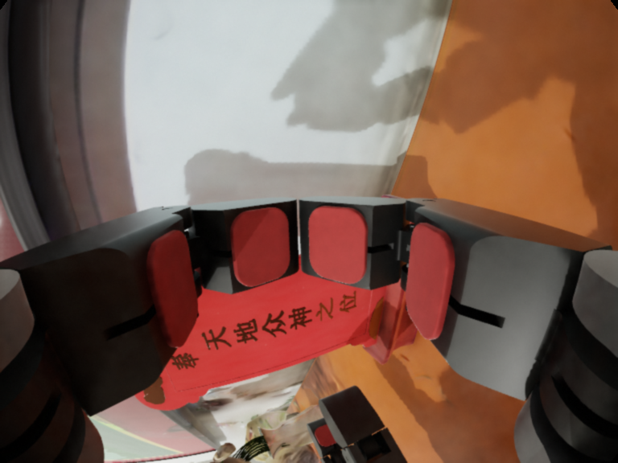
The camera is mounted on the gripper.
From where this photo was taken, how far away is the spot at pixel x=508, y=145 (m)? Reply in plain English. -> Measured from the camera, the spot at pixel x=508, y=145 is 0.163 m away.
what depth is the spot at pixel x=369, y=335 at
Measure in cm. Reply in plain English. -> From where the picture was taken, the spot at pixel x=369, y=335 is about 26.3 cm away.
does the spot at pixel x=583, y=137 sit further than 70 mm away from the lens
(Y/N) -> Y
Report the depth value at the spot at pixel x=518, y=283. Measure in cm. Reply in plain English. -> The spot at pixel x=518, y=283 is at a depth of 4.4 cm.
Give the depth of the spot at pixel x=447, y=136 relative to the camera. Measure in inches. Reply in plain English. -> The spot at pixel x=447, y=136 is at a depth of 8.5 in.
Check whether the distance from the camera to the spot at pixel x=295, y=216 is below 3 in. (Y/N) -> N
